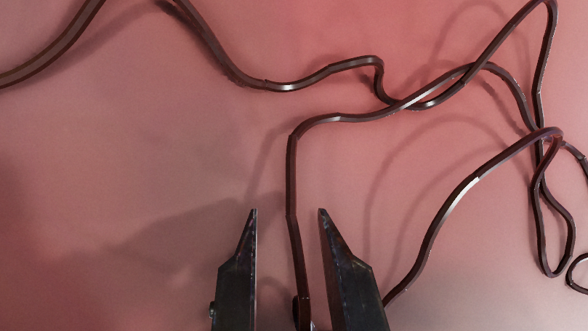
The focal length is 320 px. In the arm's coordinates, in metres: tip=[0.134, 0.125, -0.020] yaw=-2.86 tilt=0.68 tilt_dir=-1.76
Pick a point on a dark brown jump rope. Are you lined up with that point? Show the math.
Dark brown jump rope: at (46, 57)
Spot straight below the gripper: (274, 203)
Gap right in the picture ≈ -0.088 m
Gap up in the picture ≈ 0.060 m
Picture right, in the arm's axes = (cos(yaw), sin(yaw)) = (cos(-2.86), sin(-2.86)) = (-0.961, -0.278)
Picture up, in the arm's axes = (-sin(yaw), cos(yaw)) = (0.278, -0.961)
Move = gap right · picture right + gap up · picture up = -0.088 · (-0.961, -0.278) + 0.060 · (0.278, -0.961) = (0.101, -0.033) m
New position = tip + move = (0.134, 0.125) + (0.101, -0.033) = (0.235, 0.092) m
Distance to move = √(0.101² + (-0.033)²) = 0.106 m
Lined up (within 0.02 m)? 0.106 ≥ 0.02, so no
